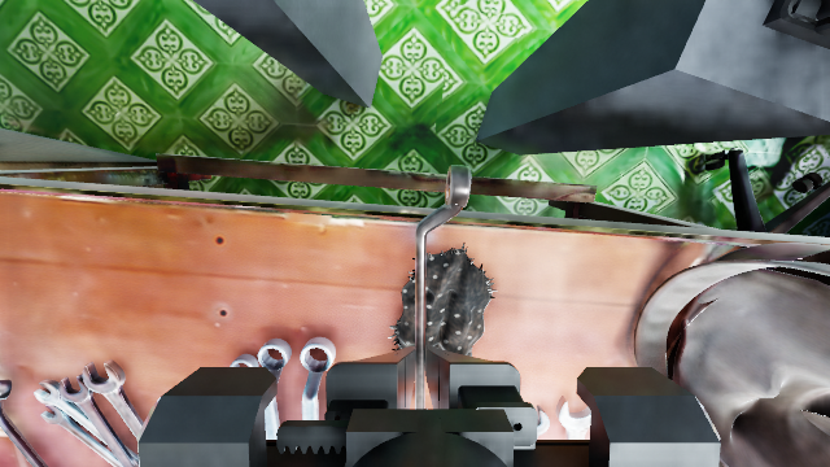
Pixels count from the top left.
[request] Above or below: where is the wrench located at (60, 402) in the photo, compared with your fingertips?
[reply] below
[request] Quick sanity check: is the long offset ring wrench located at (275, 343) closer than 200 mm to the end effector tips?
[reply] yes
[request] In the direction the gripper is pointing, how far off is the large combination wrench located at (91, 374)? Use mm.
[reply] 51
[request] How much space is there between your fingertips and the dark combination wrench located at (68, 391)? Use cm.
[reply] 30.3
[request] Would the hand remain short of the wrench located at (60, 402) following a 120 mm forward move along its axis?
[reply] no
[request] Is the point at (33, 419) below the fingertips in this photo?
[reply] yes
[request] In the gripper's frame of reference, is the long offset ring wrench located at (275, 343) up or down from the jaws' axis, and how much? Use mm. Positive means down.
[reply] 13
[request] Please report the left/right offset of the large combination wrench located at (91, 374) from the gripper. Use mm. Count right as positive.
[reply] -269
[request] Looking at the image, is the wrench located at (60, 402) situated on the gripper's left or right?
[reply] left
